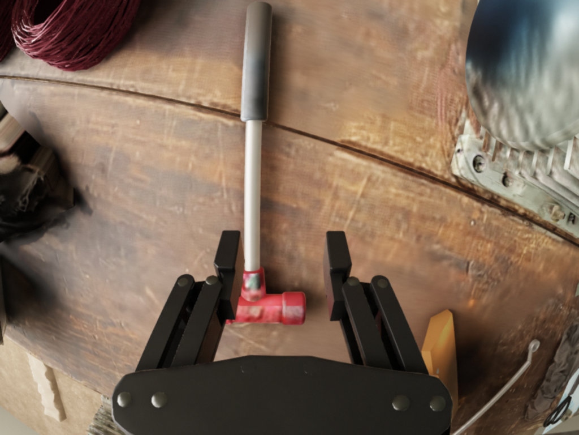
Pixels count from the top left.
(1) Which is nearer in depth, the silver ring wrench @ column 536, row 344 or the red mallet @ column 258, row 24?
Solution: Of the two, the silver ring wrench @ column 536, row 344 and the red mallet @ column 258, row 24, the one nearest the camera is the red mallet.
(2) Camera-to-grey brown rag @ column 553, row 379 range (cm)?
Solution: In camera coordinates, the grey brown rag @ column 553, row 379 has a depth of 29.6 cm.
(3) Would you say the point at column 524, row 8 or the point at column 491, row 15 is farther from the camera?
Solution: Seen from the camera, of the point at column 524, row 8 and the point at column 491, row 15 the further one is the point at column 491, row 15.
